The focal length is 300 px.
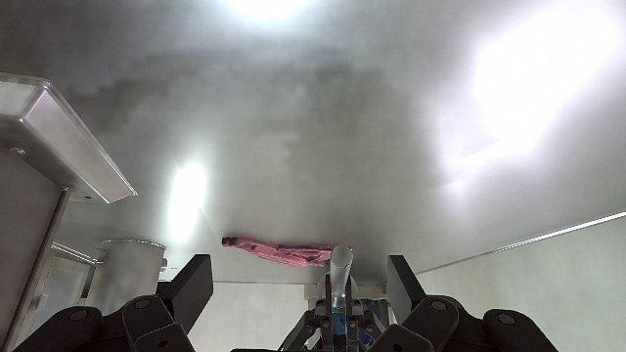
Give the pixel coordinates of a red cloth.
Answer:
(290,252)

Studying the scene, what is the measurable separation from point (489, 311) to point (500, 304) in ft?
6.586

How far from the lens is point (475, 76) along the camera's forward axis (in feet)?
0.778

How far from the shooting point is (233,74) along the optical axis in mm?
235

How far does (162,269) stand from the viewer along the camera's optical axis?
0.766 metres

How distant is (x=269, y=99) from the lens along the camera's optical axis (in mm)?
261

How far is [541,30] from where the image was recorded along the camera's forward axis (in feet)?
0.656

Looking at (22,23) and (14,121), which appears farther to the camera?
(14,121)

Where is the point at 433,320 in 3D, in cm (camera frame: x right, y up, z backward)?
(3.7, -4.4, -9.2)

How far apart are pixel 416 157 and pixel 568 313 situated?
155.0 centimetres

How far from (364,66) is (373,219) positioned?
38.1 cm

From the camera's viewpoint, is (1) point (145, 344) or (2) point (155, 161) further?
(2) point (155, 161)

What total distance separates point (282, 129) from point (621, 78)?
283mm

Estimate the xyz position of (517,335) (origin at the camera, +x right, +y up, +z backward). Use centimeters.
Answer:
(5.8, -4.5, -8.6)

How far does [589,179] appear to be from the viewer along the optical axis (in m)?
0.407

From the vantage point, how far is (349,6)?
18.4 cm

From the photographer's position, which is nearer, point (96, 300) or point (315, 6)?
point (315, 6)

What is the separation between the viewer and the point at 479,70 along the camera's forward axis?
9.11 inches
